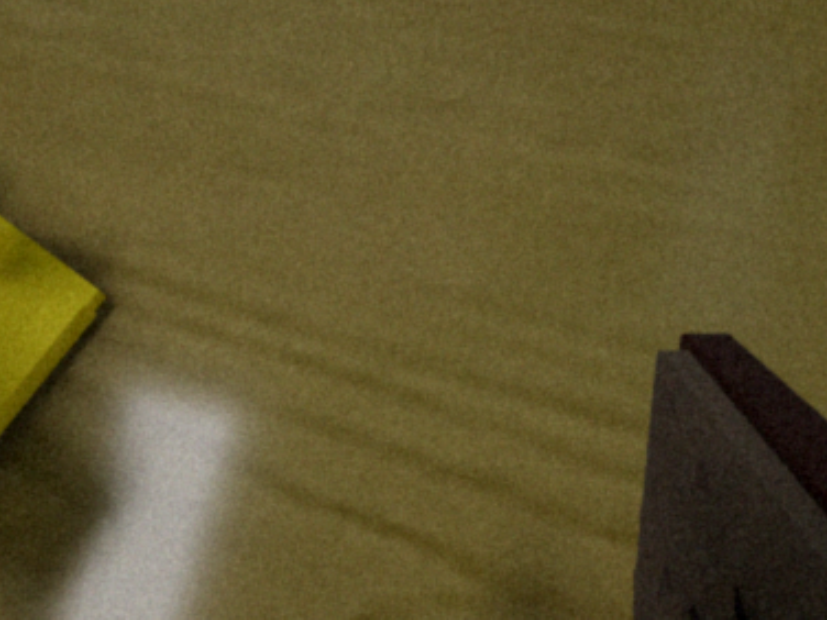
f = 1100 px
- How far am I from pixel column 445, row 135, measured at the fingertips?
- Approx. 16.2cm.
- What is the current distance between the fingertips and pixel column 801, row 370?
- Approx. 15.9cm.
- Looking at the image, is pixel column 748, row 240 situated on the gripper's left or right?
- Right.
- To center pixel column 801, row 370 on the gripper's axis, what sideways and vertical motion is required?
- Right by 9.3cm; down by 4.2cm.
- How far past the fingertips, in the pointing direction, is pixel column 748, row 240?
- Approx. 13.8cm.
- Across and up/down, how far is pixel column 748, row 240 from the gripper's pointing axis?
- Right by 8.6cm; down by 2.1cm.
